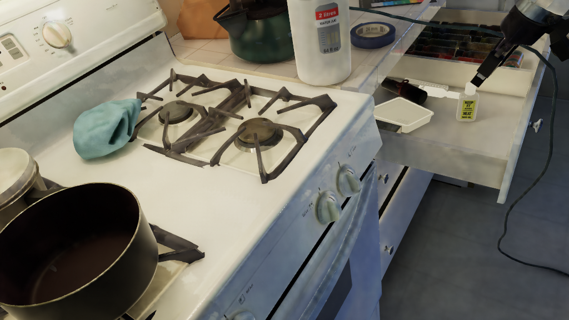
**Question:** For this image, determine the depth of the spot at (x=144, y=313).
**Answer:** ~52.1 cm

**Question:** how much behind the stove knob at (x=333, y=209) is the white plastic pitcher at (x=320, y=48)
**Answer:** ~12.2 cm

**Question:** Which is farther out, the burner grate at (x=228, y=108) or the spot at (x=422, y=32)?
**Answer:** The spot at (x=422, y=32)

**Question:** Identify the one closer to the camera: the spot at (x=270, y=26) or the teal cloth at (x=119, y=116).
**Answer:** The teal cloth at (x=119, y=116)

